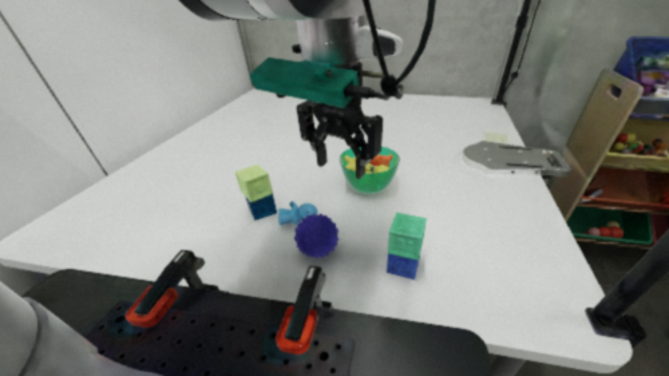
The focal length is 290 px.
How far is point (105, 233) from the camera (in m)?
0.636
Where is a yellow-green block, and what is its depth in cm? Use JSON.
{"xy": [252, 186], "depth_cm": 61.3}
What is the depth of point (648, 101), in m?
0.975
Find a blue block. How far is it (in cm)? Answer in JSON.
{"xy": [394, 264], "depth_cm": 52.4}
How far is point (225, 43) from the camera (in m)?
1.237
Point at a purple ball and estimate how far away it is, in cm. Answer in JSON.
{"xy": [325, 233], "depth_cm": 52.3}
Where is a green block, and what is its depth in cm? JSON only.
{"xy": [414, 225], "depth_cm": 48.4}
